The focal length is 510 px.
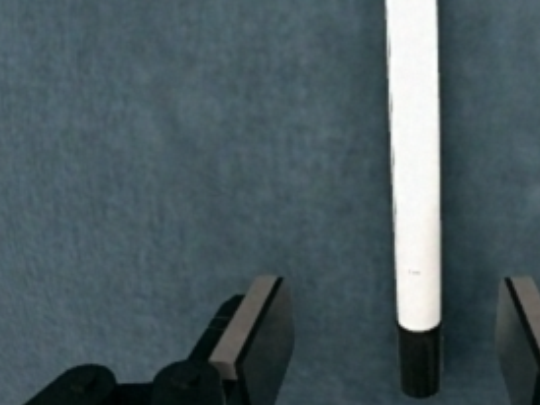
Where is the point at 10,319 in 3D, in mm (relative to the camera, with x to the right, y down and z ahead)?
(-140, 64, 247)

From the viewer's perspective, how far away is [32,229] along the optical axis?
21.6 centimetres

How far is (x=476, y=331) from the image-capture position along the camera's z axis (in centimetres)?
17.1

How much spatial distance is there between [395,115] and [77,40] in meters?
0.119

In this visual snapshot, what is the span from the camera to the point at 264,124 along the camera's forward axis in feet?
0.540

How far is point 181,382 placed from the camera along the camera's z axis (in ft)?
0.271

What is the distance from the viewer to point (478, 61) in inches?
5.40

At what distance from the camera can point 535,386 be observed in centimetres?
7.8

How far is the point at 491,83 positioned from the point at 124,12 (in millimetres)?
125

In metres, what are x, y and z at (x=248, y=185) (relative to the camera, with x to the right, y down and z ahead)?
(-0.007, -0.006, 0.174)

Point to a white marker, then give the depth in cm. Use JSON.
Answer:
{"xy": [425, 173], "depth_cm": 14.0}

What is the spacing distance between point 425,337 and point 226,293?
0.076 meters

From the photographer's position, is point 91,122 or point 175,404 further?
point 91,122

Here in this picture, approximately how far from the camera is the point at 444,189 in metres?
0.155

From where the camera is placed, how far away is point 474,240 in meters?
0.158

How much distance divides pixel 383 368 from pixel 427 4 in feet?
0.440
